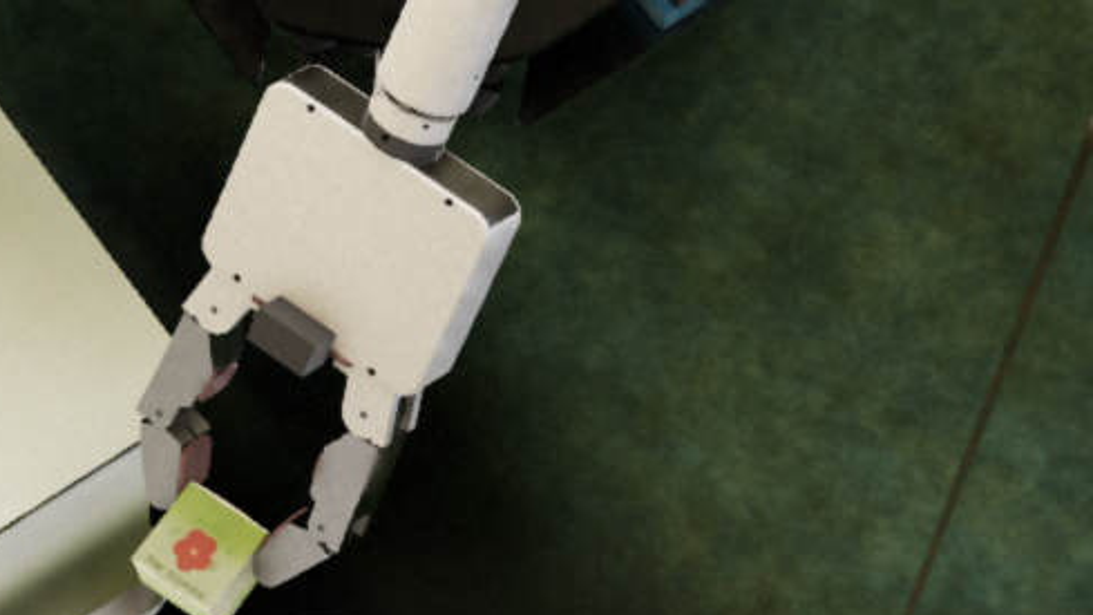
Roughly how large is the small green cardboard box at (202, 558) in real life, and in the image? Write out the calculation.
Actual span: about 6.8 cm
Edges: (171, 601), (239, 509)
Span in the image = sqrt((239 - 171)^2 + (601 - 509)^2) = 114 px
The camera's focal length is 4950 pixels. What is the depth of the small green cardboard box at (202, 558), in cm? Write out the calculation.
Depth = focal length * actual span / span in the image = 4950 * 6.8 / 114 = 295.3 cm
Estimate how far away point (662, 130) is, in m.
3.53
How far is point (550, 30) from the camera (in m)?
3.27
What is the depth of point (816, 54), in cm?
355.2
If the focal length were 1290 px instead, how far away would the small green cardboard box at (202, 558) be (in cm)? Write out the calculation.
Depth = focal length * actual span / span in the image = 1290 * 6.8 / 114 = 76.9 cm
